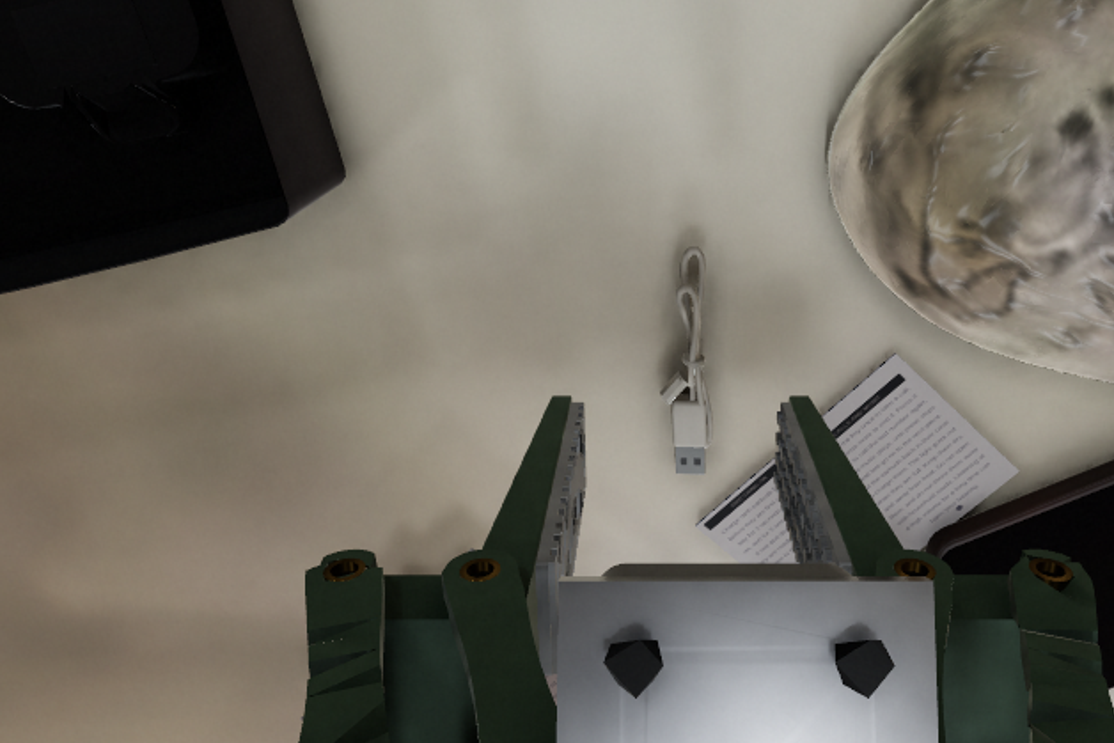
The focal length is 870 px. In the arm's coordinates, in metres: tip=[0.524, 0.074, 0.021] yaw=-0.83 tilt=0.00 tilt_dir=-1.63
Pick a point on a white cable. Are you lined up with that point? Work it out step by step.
White cable: pixel (687, 421)
Spot straight below the gripper: (672, 351)
Offset right in the image ~ 0.004 m
Offset up in the image ~ -0.019 m
Image right, in the arm's axes = (cos(yaw), sin(yaw)) = (cos(-0.83), sin(-0.83)) = (0.675, -0.738)
Image up, in the arm's axes = (-sin(yaw), cos(yaw)) = (0.738, 0.675)
Move = offset right * image right + offset up * image up = 0.004 * (0.675, -0.738) + (-0.019) * (0.738, 0.675) = (-0.011, -0.016) m
New position = tip + move = (0.524, 0.074) + (-0.011, -0.016) = (0.513, 0.058) m
Length of the move = sqrt((-0.011)**2 + (-0.016)**2) = 0.019 m
Lined up (within 0.02 m)? 0.019 < 0.02, so yes
